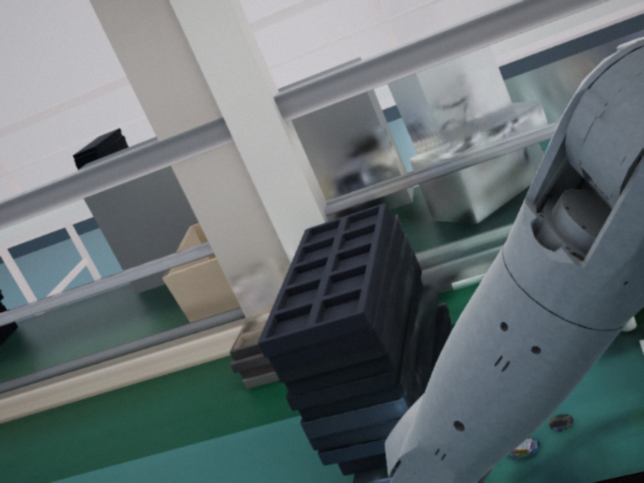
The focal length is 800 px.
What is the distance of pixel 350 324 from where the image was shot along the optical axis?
1.003 meters

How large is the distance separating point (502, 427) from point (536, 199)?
19.7 centimetres

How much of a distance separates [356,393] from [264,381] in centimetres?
69.9

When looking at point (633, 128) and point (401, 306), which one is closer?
point (633, 128)

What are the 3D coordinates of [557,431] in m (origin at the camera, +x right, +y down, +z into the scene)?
(0.360, 0.290, 1.218)

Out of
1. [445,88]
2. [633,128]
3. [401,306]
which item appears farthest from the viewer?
[445,88]

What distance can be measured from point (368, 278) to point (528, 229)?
488 mm

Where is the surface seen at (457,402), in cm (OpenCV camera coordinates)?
(11.6, 13.9, 68.4)

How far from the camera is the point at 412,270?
1.322 meters

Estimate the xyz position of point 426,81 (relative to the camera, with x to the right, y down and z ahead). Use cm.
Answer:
(26.1, -39.9, 198.8)

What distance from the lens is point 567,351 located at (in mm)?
616

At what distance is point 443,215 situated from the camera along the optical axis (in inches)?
84.72

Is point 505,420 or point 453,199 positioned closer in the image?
point 505,420

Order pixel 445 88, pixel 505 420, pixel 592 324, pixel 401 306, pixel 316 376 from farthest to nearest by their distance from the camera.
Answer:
pixel 445 88, pixel 401 306, pixel 316 376, pixel 505 420, pixel 592 324

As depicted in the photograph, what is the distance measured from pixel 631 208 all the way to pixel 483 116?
1593 mm

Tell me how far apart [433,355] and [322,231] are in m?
0.281

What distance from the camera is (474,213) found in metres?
2.049

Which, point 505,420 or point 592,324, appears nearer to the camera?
point 592,324

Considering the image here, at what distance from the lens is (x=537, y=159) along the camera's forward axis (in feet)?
7.092

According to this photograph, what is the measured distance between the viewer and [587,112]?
554 mm

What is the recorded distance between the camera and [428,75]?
1990 millimetres

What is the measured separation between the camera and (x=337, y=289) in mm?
1123

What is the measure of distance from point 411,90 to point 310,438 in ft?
3.774
